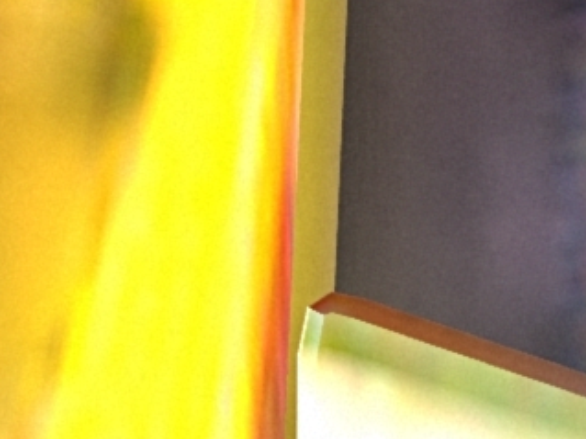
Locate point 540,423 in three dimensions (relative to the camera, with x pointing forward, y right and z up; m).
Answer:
(0.119, 0.020, -0.016)

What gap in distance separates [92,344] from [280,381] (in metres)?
0.02

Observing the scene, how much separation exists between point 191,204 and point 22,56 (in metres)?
0.03

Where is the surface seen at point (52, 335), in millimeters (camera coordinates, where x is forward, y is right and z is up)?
(169, -26, -13)

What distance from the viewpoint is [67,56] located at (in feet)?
0.57

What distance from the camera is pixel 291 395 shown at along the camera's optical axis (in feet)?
0.55

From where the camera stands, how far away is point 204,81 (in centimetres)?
17.1

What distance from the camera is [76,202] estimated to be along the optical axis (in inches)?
6.73

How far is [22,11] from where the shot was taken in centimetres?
17.4

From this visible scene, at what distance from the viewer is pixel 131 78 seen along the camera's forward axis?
0.17 metres

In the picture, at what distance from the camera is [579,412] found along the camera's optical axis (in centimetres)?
11.9

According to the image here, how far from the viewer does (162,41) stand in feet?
0.57

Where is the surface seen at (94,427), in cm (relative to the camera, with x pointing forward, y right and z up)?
(16.7, -2.2, -2.3)

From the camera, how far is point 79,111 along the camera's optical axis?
17.2cm
